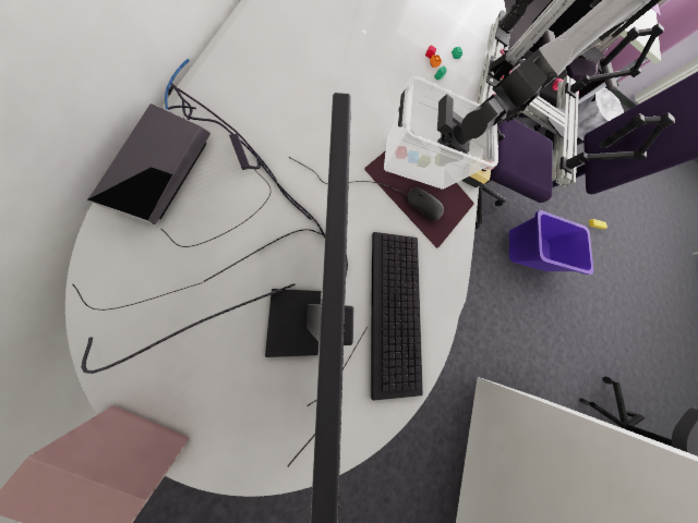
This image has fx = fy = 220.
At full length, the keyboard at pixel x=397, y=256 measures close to 446 mm.
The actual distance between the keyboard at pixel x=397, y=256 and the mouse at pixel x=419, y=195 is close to 215 mm.
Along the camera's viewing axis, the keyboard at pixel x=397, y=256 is 635 mm out.
